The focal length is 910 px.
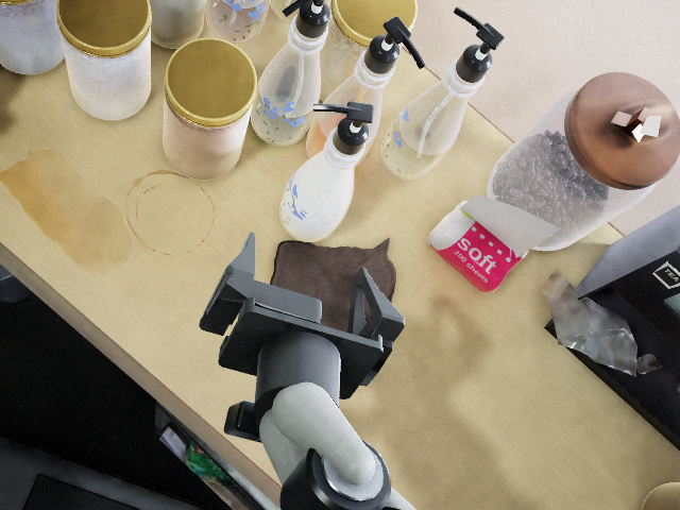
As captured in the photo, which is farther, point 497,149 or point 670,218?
point 497,149

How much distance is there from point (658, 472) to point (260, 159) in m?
0.582

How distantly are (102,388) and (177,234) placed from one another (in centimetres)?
101.1

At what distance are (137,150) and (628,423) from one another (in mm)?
645

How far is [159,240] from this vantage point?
100.7cm

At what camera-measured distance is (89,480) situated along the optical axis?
169.3 centimetres

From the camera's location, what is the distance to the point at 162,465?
1.906 metres

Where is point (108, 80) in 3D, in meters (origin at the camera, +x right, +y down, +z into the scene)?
(-0.236, -0.178, 0.932)

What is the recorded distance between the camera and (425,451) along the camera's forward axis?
1004 millimetres

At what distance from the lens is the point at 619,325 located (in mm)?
1024

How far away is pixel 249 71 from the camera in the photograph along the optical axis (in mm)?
893

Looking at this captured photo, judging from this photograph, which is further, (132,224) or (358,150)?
(132,224)

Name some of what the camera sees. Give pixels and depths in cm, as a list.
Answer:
- clear pump bottle [286,83]: 92.7 cm
- brown jar lid [613,151]: 88.7 cm
- pinkish brown jar [193,163]: 98.2 cm
- pink tissue pack [492,225]: 102.9 cm
- crumpled plastic bag [593,332]: 101.7 cm
- white pump bottle [321,176]: 88.4 cm

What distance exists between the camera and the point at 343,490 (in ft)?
1.788

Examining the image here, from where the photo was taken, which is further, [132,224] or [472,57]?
[132,224]

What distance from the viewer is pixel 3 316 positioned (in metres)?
1.922

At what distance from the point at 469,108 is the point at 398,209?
6.49 inches

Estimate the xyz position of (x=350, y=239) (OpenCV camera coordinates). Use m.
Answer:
(0.012, -0.018, 1.051)
